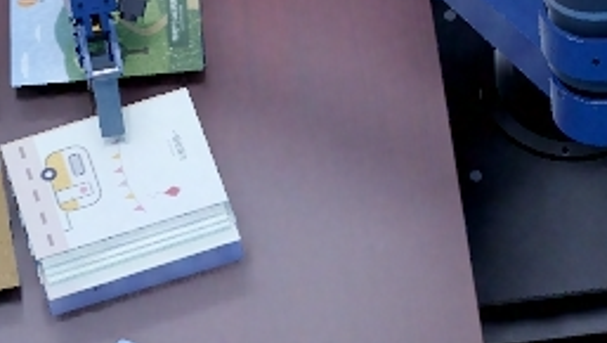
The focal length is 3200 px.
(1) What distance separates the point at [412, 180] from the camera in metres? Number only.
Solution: 2.91
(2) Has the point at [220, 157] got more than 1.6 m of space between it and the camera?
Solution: Yep
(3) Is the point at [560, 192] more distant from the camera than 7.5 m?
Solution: Nope
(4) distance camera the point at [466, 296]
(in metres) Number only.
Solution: 2.85
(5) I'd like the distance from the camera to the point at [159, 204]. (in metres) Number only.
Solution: 2.83
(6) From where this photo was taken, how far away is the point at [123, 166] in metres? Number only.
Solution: 2.86
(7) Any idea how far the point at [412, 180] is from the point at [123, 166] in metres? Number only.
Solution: 0.26
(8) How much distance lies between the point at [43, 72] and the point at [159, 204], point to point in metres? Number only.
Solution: 0.19
